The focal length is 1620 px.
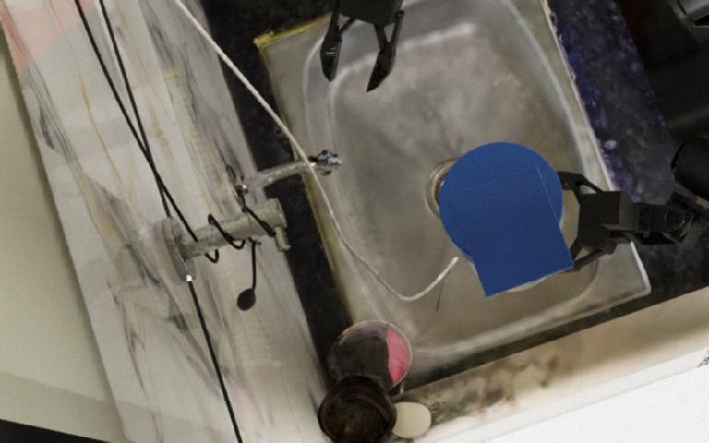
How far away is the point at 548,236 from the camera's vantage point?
1387mm

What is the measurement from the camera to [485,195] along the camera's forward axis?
4.600 ft

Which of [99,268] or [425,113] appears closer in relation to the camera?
[99,268]

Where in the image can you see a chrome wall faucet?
(241, 188)

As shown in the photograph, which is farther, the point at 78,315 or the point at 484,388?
the point at 484,388

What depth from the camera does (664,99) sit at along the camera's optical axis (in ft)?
10.207

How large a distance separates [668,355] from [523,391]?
214mm

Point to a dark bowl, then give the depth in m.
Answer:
(343,405), 2.338 m

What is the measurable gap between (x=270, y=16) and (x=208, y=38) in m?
1.017

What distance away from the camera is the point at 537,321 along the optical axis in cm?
252.6

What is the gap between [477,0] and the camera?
2.699m

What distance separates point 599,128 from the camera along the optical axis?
257.0cm

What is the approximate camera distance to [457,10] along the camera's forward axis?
2.740 m

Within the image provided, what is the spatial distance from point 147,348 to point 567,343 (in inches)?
40.97

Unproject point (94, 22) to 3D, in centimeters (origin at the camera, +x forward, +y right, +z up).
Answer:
(174.0, -27.9, 21.4)

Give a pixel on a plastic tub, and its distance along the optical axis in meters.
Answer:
(399, 367), 2.489 meters

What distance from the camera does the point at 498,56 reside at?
2.793m

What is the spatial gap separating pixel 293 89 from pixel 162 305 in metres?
1.136

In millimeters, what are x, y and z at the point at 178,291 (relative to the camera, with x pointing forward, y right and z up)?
(1667, -181, -72)

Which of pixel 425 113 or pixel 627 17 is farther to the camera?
pixel 627 17
